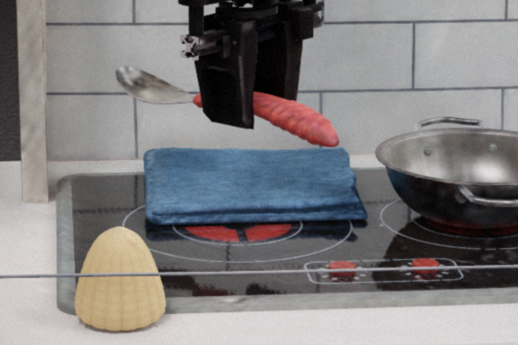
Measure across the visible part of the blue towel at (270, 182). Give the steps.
Actual size ≈ 10.2 cm
Edges: (145, 187), (356, 180)
Size in pixels = √((356 - 145)² + (187 - 180)²) = 211 px
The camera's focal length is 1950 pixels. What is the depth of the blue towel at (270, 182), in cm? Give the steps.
Distance = focal length · actual size / size in pixels = 1950 · 10.2 / 211 = 94.3 cm
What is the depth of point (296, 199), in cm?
92.3
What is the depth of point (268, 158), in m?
0.99
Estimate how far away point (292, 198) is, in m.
0.93
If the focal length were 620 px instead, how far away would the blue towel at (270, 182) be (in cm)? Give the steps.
Distance = focal length · actual size / size in pixels = 620 · 10.2 / 211 = 30.0 cm
